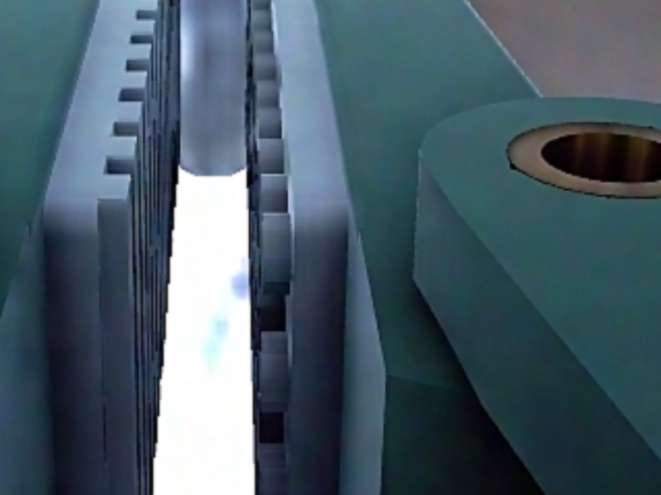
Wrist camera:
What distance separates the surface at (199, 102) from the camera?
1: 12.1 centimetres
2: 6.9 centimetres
1
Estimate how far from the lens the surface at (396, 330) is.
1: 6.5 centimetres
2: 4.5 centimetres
2
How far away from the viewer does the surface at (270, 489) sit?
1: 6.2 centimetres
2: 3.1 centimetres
1
